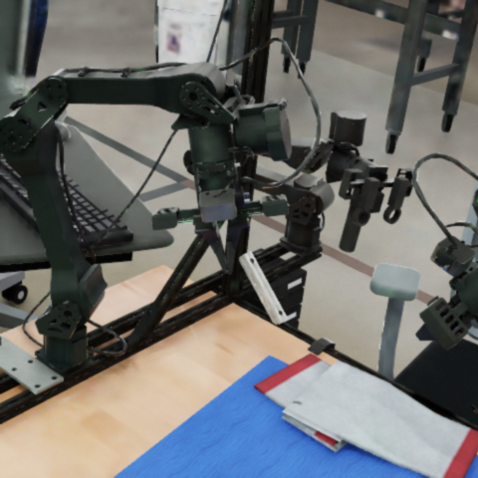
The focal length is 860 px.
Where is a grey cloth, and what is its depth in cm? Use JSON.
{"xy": [354, 396], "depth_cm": 120.2}
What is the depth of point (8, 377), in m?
1.261
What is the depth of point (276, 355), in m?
1.449
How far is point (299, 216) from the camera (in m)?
1.718
